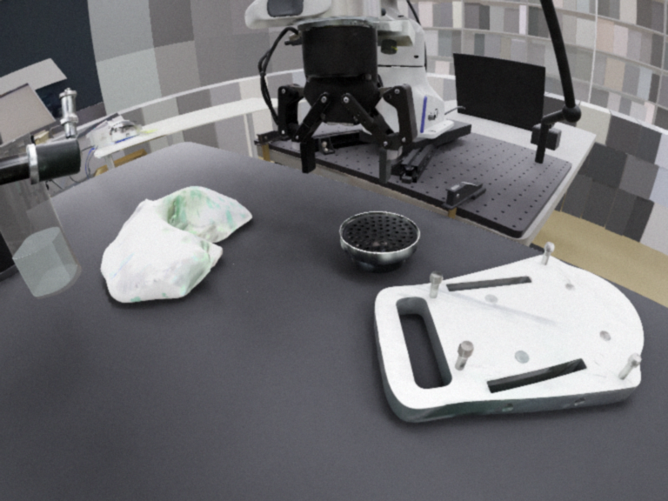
Prompt: I want to know how far the white board at <518, 347> is from the camera. Give it in centimetres. Answer in JSON.
Response: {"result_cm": 23.2}

Prompt: I want to know how far the point at <361, 419> is from the camera. Give it in centimetres. Answer in JSON.
Response: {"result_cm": 21.9}

Prompt: I want to know how far the point at <420, 415> is from the camera. Give it in centimetres. Answer in JSON.
Response: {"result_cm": 20.6}

Prompt: I want to know how far the black round perforated dish at <390, 247> is from the camera. Give it in centimetres. Answer in JSON.
Response: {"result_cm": 33.9}

